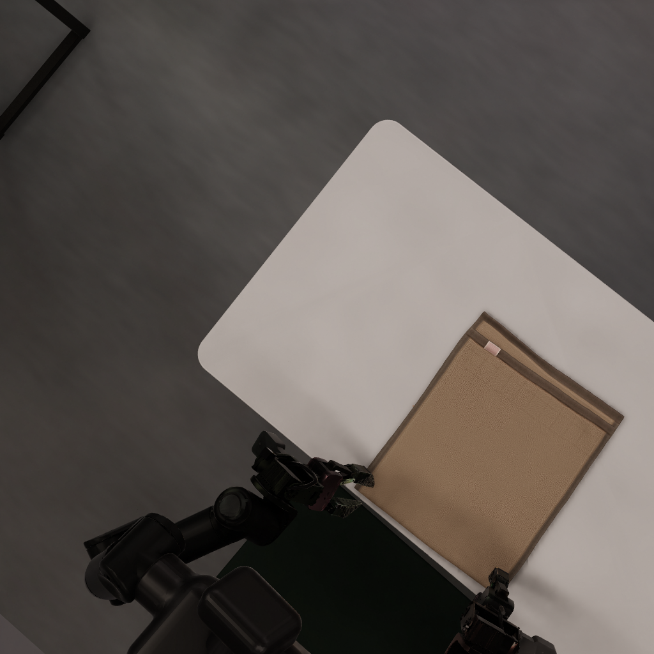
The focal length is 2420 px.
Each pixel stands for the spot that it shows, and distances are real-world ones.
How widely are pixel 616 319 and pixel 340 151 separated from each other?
1.161 metres

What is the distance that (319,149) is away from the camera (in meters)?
5.435

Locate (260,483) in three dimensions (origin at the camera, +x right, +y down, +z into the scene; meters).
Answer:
(-0.117, 0.277, 4.276)

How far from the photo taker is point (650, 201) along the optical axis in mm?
5267

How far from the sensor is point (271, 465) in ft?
14.057

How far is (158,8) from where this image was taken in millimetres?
5558

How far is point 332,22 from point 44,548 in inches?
53.24

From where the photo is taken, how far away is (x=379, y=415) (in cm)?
452.3

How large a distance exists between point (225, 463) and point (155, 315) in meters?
0.375

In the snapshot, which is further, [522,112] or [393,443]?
[522,112]

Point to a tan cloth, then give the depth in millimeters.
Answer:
(477, 491), 4463 millimeters

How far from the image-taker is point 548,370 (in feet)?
14.636

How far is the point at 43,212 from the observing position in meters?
5.551

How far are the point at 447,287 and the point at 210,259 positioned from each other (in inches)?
41.51

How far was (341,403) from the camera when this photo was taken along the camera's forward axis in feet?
14.897

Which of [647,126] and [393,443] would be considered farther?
[647,126]

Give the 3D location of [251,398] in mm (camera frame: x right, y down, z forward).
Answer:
(-142, 135, 4578)
